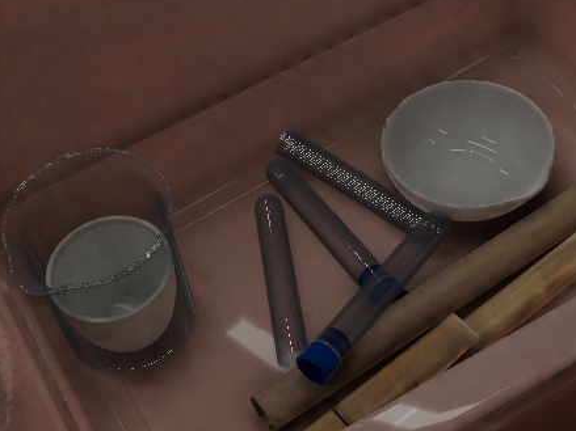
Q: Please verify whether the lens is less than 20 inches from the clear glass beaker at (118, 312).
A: yes
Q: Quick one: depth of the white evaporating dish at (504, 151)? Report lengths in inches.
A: 16.2 inches
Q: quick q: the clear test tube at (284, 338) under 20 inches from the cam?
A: yes
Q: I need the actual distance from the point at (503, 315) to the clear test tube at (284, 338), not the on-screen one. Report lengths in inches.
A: 3.1 inches
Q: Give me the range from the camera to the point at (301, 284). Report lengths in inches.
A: 15.1 inches
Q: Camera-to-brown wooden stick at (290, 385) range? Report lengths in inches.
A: 13.5 inches
